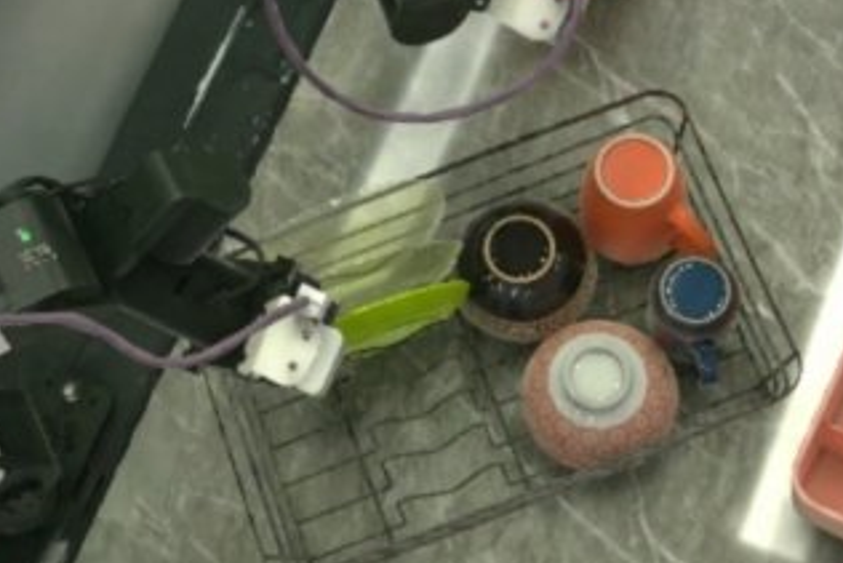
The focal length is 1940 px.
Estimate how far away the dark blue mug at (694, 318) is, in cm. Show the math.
Physical size ≈ 6.3 cm
Endpoints: (648, 310), (735, 326)
Apparent size = √((735 - 648)² + (326 - 310)²) = 88 px
Depth = focal length × physical size / apparent size = 1940 × 6.3 / 88 = 138.9 cm
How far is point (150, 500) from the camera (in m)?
1.50
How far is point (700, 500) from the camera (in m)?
1.44
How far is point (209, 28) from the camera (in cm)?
165.0
